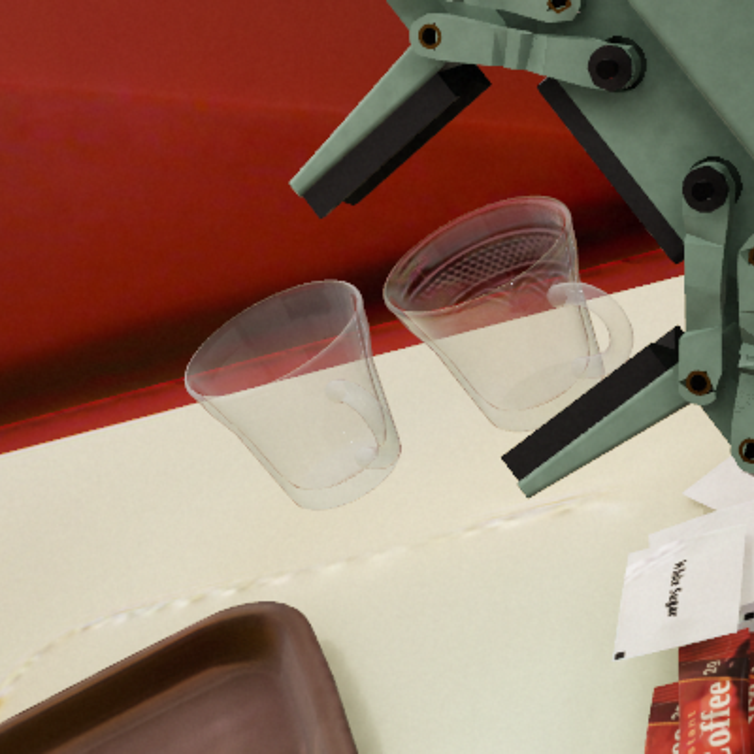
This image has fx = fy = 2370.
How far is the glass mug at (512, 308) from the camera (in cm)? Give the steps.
True size ≈ 7.1 cm
Edges: (443, 362), (578, 259)
Apparent size = √((578 − 443)² + (362 − 259)²) = 170 px
Distance = focal length × true size / apparent size = 2370 × 7.1 / 170 = 99.0 cm
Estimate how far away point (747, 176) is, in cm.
52.9
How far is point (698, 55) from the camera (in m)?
0.519
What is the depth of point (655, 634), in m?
0.785
